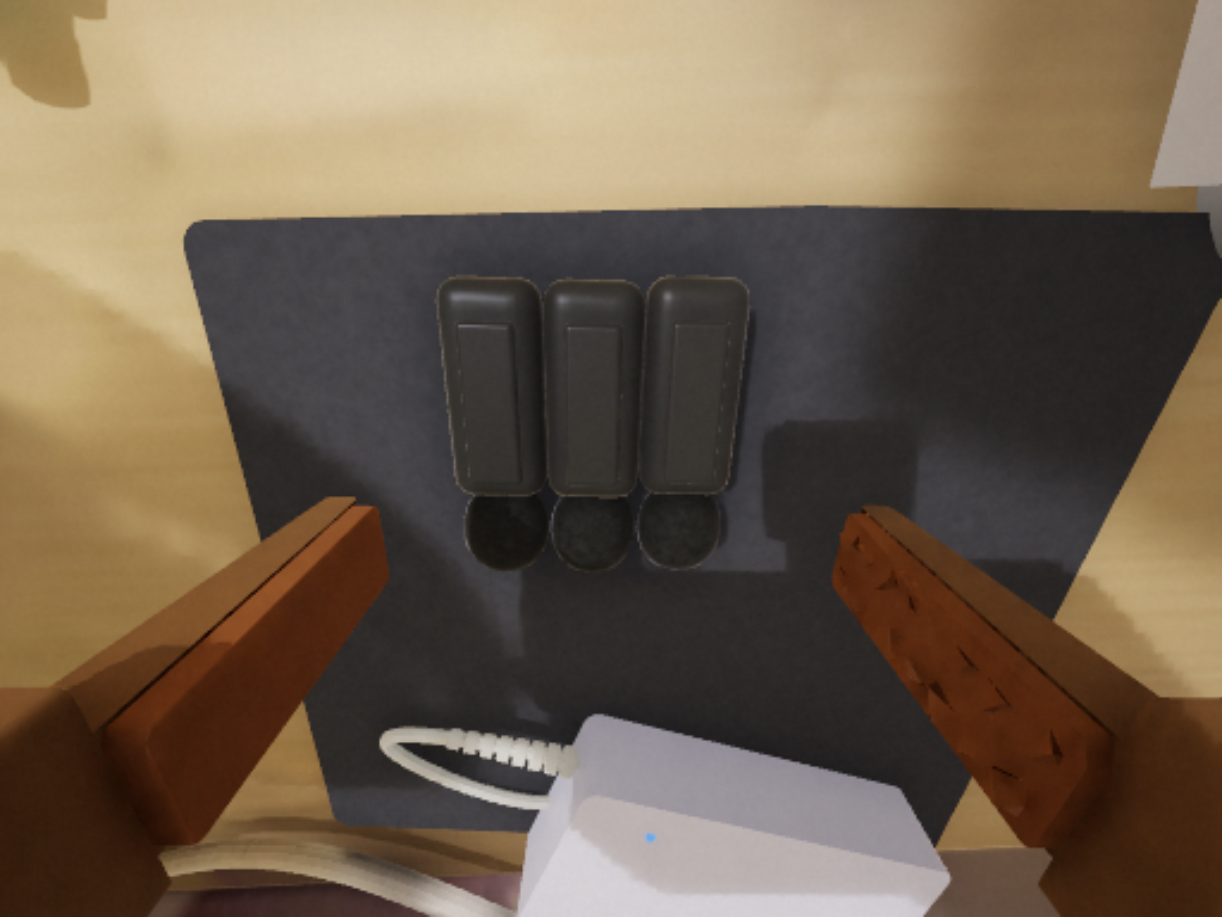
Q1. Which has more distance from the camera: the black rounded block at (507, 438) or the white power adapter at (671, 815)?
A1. the white power adapter

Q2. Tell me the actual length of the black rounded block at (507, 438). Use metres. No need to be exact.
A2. 0.06 metres

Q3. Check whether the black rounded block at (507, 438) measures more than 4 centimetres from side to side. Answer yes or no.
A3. no

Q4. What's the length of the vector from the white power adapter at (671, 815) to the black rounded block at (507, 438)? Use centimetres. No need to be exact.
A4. 10 centimetres

